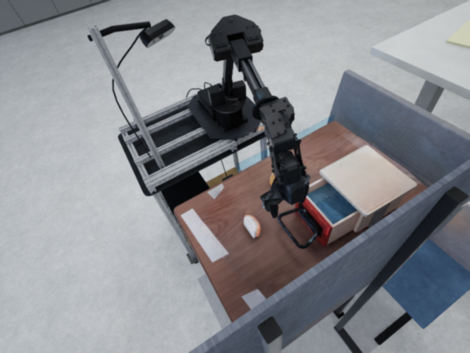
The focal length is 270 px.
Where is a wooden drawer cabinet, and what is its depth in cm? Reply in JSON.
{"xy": [353, 174], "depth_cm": 61.0}
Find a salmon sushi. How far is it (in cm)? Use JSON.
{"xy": [248, 220], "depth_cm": 64.5}
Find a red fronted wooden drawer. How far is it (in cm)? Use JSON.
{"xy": [326, 227], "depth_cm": 55.6}
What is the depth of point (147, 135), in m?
0.761
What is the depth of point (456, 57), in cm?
87.3
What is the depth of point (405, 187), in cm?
57.4
